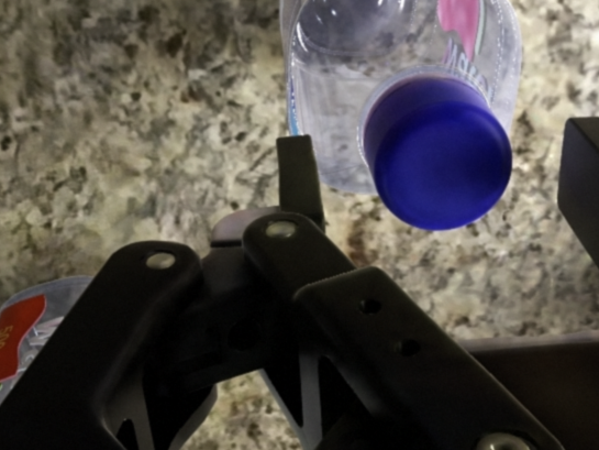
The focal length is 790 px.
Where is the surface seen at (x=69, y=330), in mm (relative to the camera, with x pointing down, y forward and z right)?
(13, 102, -29)

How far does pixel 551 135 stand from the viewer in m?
0.361

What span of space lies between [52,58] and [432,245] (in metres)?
0.193

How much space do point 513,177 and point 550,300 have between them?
0.075 m

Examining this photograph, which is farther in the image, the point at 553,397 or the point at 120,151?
the point at 120,151

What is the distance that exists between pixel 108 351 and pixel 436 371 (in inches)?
1.59

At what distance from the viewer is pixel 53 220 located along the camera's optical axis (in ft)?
1.216

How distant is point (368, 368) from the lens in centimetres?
8.7

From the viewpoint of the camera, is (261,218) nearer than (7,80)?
Yes

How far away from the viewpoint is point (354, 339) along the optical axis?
0.090 m

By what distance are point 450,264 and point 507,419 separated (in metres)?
0.318

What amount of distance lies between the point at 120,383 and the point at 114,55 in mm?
262

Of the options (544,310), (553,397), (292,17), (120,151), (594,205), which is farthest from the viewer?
(544,310)

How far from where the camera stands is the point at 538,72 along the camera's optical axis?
34.6 centimetres

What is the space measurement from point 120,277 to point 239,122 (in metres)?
0.245

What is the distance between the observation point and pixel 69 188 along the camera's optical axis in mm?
363

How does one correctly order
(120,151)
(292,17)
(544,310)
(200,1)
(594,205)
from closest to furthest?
(594,205) → (292,17) → (200,1) → (120,151) → (544,310)

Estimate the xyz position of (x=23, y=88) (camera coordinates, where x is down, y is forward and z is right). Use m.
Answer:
(-0.058, 0.341, -0.117)

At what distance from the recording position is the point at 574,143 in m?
0.159

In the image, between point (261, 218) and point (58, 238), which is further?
point (58, 238)

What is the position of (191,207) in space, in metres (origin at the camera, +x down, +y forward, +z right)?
(-0.008, 0.370, -0.050)

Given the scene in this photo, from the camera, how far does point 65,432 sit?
3.39 inches

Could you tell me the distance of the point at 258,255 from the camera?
0.381 feet
